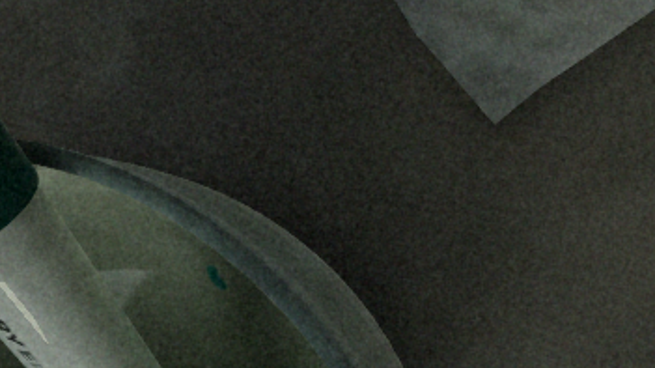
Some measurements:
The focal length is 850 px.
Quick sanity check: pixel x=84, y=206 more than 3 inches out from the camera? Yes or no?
Yes
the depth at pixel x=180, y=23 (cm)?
21 centimetres
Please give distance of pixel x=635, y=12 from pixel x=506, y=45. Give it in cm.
3 centimetres
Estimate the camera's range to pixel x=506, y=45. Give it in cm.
18 centimetres
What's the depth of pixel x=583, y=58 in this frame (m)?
0.18 metres
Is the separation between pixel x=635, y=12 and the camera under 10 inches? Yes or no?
Yes
